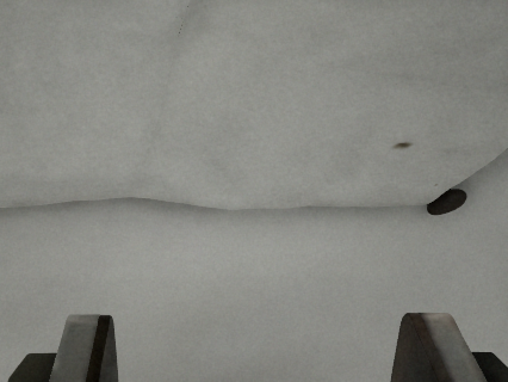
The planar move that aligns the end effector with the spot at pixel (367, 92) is 3 cm to the right and 2 cm up.
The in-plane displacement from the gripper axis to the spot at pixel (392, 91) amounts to 3 cm to the right and 2 cm up.
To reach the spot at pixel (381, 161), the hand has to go right.
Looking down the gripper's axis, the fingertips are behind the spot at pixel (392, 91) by 6 cm.
